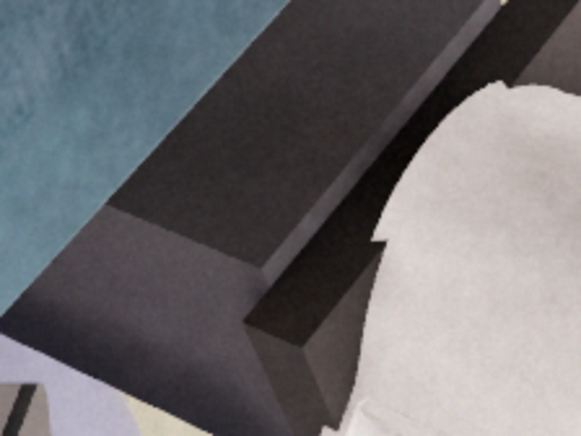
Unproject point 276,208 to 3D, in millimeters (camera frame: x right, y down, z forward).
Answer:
(-5, -3, 643)

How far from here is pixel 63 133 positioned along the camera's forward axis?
20.99 inches

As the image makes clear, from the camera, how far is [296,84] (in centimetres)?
68.0

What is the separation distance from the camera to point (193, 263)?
658mm

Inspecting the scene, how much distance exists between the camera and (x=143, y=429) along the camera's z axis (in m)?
1.831

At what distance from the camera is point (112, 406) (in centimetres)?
114.9

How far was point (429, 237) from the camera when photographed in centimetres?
63.1

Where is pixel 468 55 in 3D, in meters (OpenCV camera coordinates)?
(0.061, -0.056, 0.681)

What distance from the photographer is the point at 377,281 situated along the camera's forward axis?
0.636 m

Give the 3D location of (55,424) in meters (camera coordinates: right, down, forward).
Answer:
(-0.131, 0.115, 1.113)

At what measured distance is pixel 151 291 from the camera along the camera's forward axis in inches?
27.51

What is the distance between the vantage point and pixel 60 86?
0.527m
